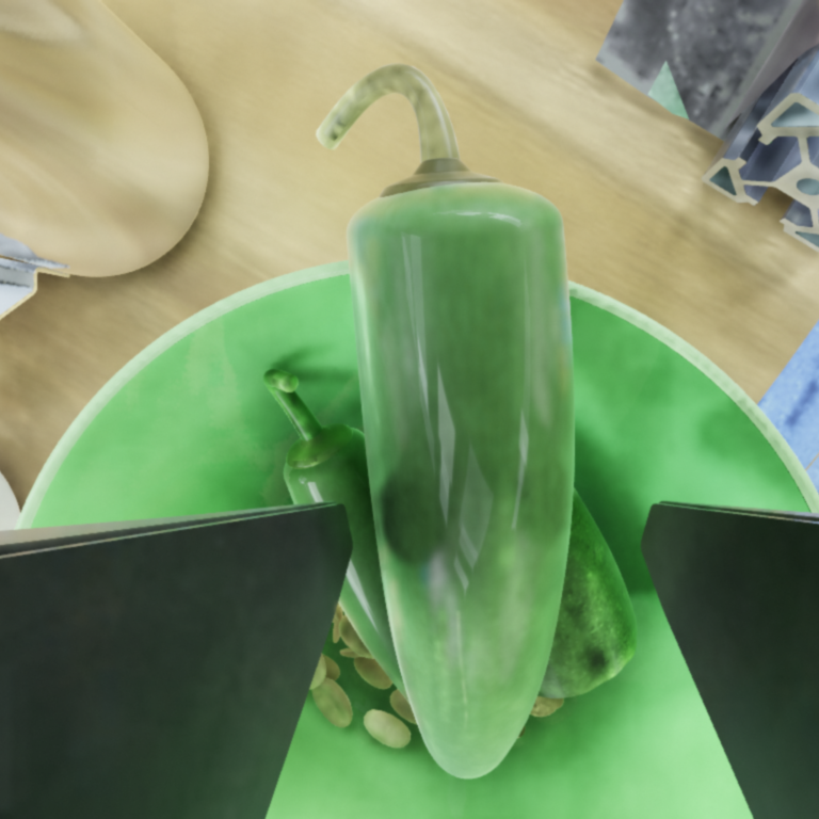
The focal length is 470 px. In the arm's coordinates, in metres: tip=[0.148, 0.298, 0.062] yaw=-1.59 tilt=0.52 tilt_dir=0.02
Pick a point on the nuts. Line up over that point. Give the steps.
Nuts: at (337, 704)
Spot straight below the gripper: (495, 496)
Error right in the image ≈ -0.045 m
Error up in the image ≈ -0.067 m
Image right, in the arm's axes = (cos(yaw), sin(yaw)) = (cos(-1.59), sin(-1.59)) = (-0.019, -1.000)
Image up, in the arm's axes = (-sin(yaw), cos(yaw)) = (1.000, -0.019)
Move = error right · image right + error up · image up = -0.045 · (-0.019, -1.000) + (-0.067) · (1.000, -0.019) = (-0.066, 0.046) m
Goal = tip + move = (0.148, 0.298) + (-0.066, 0.046) = (0.082, 0.344) m
Distance to move = √((-0.066)² + 0.046²) = 0.080 m
Lined up before moving (within 0.02 m)? 0.080 ≥ 0.02, so no
